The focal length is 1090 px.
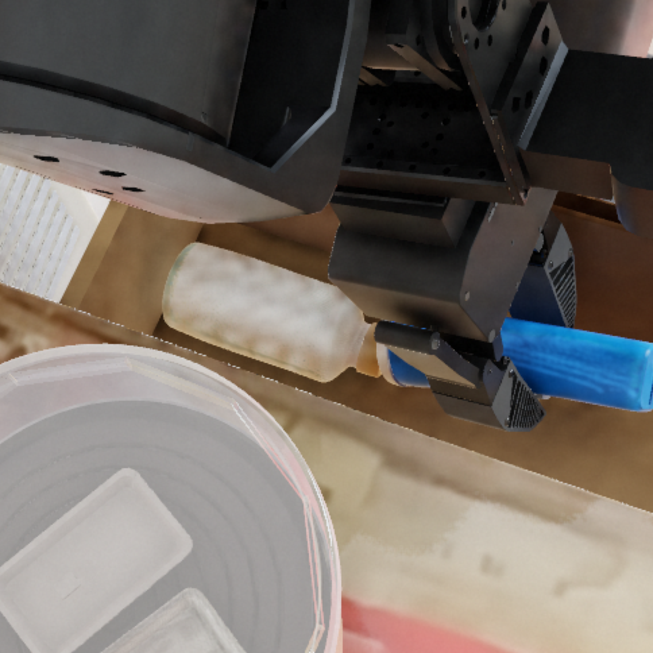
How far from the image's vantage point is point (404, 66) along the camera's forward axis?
0.30 m

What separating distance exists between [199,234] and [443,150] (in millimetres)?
295

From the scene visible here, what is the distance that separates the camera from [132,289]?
22.43 inches

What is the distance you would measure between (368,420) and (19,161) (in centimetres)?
22.0

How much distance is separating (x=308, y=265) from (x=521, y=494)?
0.25m

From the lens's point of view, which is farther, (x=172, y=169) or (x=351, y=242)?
(x=351, y=242)

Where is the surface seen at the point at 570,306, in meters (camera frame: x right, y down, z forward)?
(0.110, -0.009, 0.499)

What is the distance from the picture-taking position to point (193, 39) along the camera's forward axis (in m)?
0.22

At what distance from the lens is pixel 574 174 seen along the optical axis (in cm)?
32.4

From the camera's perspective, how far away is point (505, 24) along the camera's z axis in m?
0.31

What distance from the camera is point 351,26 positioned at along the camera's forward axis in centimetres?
27.1

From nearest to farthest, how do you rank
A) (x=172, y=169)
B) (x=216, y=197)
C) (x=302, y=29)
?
(x=172, y=169) → (x=216, y=197) → (x=302, y=29)

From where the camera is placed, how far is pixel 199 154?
8.96 inches

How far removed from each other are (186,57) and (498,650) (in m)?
0.25

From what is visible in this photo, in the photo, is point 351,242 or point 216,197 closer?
point 216,197

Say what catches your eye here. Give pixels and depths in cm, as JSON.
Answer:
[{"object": "round tub", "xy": [200, 389], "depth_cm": 29.1}, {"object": "small white bottle", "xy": [317, 337], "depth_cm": 55.5}]

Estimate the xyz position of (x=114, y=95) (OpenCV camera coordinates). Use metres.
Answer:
(-0.041, -0.044, 0.212)

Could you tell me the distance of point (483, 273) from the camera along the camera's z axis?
0.38 m
